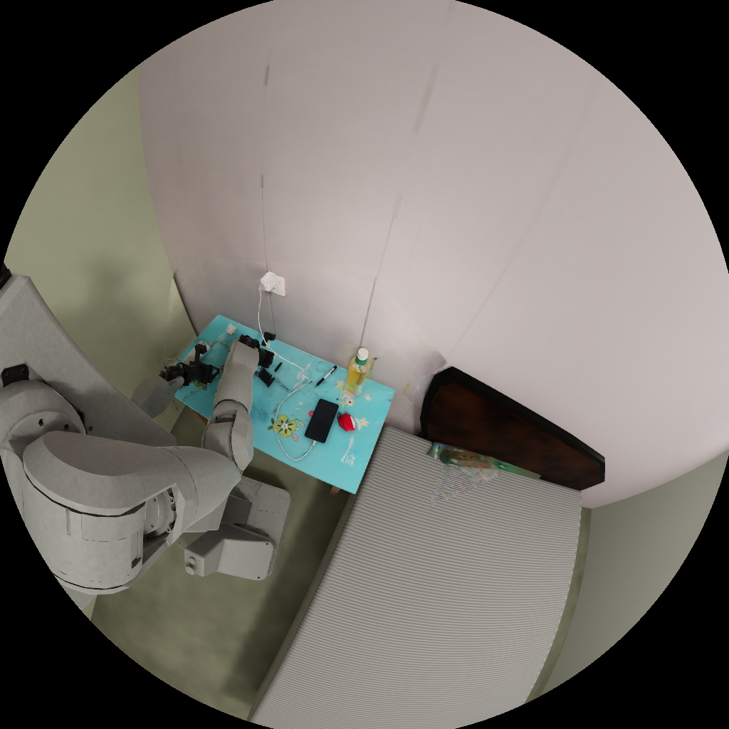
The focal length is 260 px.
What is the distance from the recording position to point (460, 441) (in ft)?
3.894

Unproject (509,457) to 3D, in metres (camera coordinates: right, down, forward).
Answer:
(0.757, 0.486, 1.148)

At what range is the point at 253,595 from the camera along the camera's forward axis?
0.973m

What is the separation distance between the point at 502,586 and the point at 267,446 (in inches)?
52.74

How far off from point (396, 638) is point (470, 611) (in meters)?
0.375

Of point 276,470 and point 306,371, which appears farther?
point 276,470

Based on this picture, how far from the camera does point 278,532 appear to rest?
105.4 cm

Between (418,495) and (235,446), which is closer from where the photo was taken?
(235,446)

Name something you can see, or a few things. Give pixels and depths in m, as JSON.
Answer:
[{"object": "black rectangular slab", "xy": [321, 416], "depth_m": 0.975}, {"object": "yellow bottle", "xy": [359, 372], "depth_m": 0.925}]

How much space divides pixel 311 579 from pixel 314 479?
0.643 metres

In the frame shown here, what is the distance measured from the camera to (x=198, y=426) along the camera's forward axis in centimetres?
149.4

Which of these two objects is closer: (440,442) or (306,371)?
(306,371)

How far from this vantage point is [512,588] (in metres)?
0.820

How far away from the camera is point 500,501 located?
1.106 m

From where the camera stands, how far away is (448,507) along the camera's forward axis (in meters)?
1.066

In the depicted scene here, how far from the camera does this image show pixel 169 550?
977 millimetres

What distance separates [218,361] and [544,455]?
1.622 meters

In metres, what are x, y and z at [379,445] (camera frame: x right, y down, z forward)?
(0.074, 0.390, 1.207)
